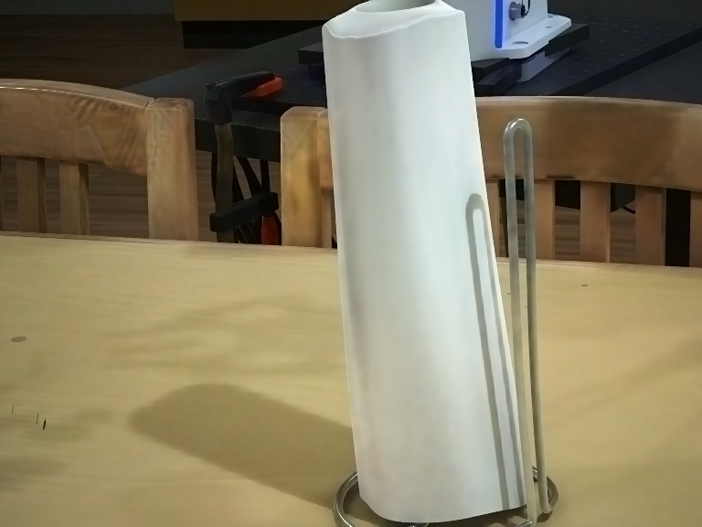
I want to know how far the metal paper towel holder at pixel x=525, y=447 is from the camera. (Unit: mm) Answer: 1016
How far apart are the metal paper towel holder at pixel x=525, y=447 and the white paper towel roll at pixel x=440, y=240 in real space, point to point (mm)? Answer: 125
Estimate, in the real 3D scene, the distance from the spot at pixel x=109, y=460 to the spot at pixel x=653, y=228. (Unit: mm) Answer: 539
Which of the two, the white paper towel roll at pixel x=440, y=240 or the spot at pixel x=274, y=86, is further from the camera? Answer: spot at pixel x=274, y=86
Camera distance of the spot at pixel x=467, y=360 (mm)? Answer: 1012
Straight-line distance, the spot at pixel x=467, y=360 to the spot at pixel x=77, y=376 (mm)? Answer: 378
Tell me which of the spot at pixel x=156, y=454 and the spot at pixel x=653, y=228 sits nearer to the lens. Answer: spot at pixel x=156, y=454
